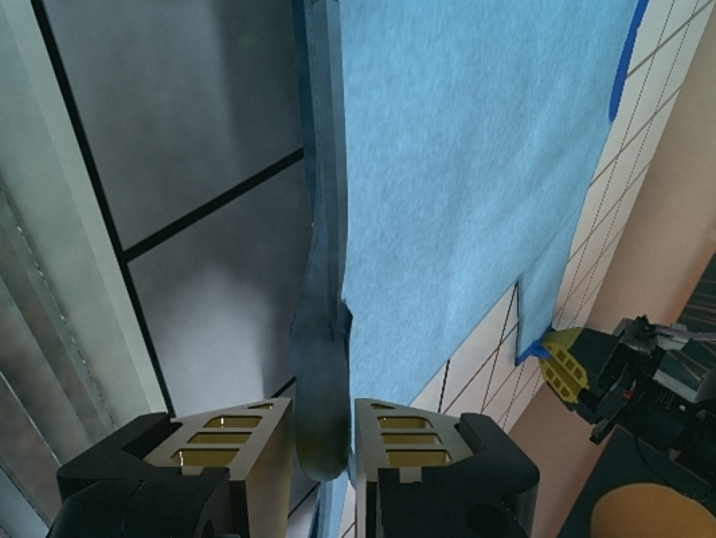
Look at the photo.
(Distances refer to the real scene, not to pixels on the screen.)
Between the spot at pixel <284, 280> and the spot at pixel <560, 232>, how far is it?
14 inches.
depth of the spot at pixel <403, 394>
14 inches.
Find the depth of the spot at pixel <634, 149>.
25 inches.
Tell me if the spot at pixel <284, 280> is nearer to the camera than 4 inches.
No.
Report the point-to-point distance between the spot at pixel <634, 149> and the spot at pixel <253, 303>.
22 inches.
